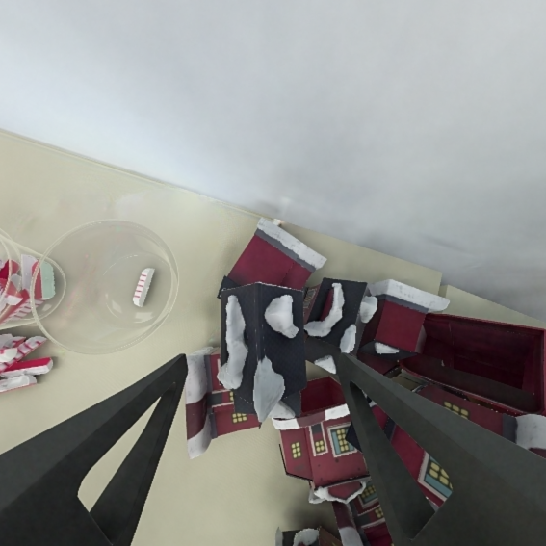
Find the distance between the red-white half-cylinders @ 13,382 and the camera. Answer in cm. Answer in a sentence.
Answer: The red-white half-cylinders @ 13,382 is at a depth of 19.0 cm.
How far would I have to move to get from the red-white half-cylinders @ 13,382 to the clear plastic bowl @ 90,271 in a straight line? Answer in cm. Answer in a sentence.
Answer: The clear plastic bowl @ 90,271 lies at a distance from the red-white half-cylinders @ 13,382 of about 15.1 cm.
Work out which of the point at 245,301 and the clear plastic bowl @ 90,271 is closer to the camera. Answer in a sentence.
Answer: Measured from the camera, the closer of the point at 245,301 and the clear plastic bowl @ 90,271 is the point at 245,301.
What's the distance from my viewpoint to the point at 225,236? Answer in cm. Answer in a sentence.
Answer: The camera's distance to the point at 225,236 comes out to 27.1 cm.
